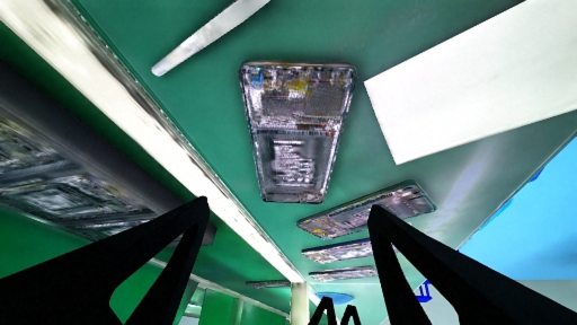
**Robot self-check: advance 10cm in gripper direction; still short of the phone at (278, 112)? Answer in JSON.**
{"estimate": false}

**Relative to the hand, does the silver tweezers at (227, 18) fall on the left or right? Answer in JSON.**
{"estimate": "left"}

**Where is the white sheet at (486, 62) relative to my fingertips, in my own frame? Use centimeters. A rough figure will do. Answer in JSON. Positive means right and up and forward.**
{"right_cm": 11, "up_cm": 7, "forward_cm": 5}

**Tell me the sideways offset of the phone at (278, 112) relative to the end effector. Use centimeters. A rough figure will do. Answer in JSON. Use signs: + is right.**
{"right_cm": -1}

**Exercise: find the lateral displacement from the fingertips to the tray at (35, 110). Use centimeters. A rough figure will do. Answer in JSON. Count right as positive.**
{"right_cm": -20}

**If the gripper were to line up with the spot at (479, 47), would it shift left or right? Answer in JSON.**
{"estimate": "right"}

